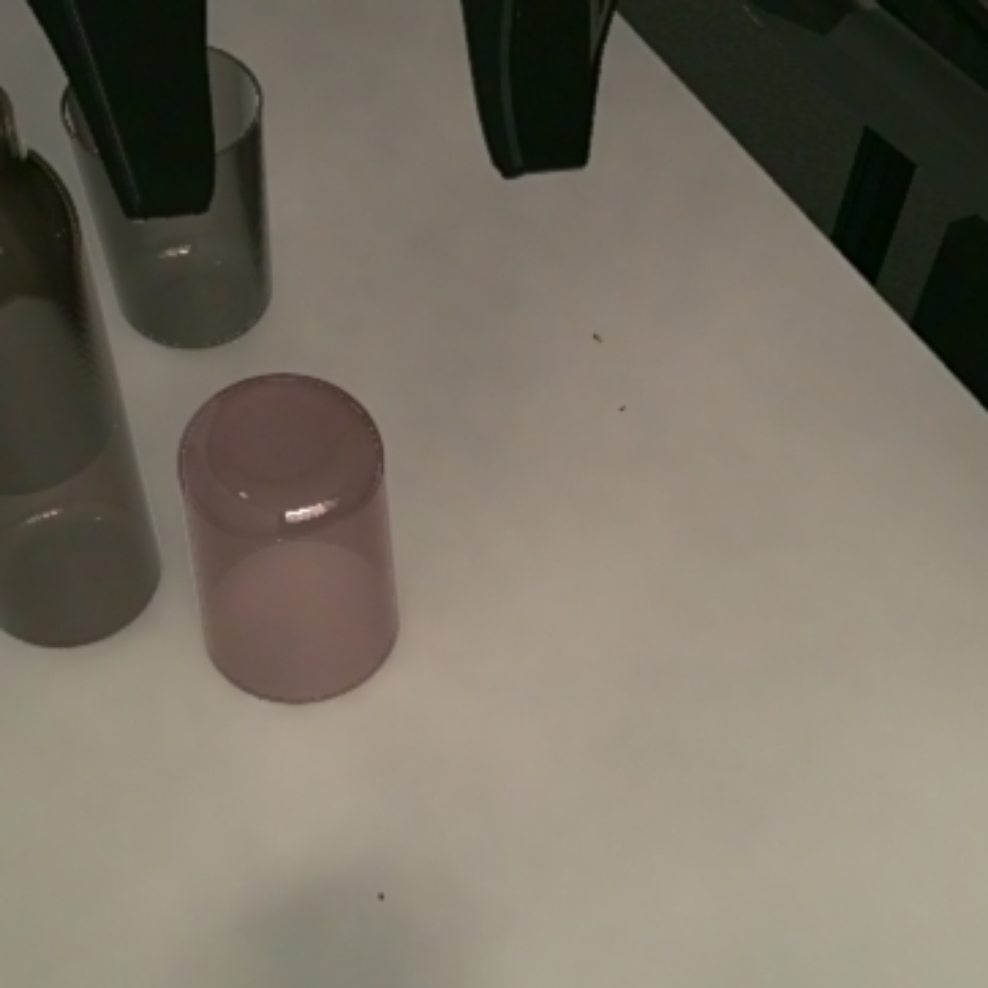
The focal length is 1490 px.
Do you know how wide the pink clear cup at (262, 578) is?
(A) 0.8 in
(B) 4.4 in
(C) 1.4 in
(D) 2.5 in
(D) 2.5 in
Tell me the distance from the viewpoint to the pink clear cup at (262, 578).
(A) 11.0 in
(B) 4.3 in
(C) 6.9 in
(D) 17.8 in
(D) 17.8 in
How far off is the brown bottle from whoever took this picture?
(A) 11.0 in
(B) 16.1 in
(B) 16.1 in
